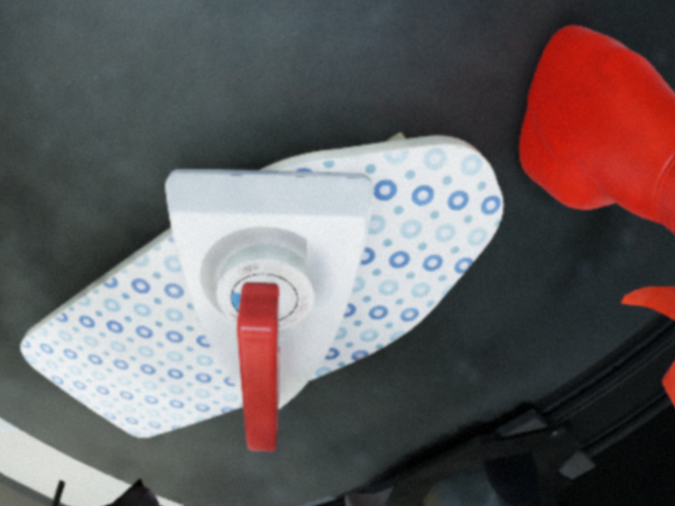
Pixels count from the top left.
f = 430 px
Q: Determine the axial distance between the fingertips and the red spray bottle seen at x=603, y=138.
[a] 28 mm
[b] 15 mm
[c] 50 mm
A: [c] 50 mm
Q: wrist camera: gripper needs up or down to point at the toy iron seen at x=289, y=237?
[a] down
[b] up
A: [b] up
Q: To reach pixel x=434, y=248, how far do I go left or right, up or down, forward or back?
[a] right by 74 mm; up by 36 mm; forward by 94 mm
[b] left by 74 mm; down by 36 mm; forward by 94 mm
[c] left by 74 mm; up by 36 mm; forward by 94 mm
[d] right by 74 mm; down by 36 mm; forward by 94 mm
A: [a] right by 74 mm; up by 36 mm; forward by 94 mm
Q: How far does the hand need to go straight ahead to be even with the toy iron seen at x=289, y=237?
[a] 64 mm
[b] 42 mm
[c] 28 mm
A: [a] 64 mm
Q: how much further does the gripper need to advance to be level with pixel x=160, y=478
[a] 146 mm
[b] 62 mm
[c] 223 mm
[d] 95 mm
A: [c] 223 mm
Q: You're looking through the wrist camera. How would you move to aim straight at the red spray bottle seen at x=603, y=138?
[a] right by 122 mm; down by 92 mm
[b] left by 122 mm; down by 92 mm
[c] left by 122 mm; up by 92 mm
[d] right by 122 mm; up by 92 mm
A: [d] right by 122 mm; up by 92 mm
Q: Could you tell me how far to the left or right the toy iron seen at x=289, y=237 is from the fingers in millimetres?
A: Right by 10 mm
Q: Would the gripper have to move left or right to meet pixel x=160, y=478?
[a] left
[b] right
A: [a] left
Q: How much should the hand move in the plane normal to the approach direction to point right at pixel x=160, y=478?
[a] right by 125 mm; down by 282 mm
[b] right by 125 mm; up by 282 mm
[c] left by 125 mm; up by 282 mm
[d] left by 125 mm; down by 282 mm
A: [d] left by 125 mm; down by 282 mm
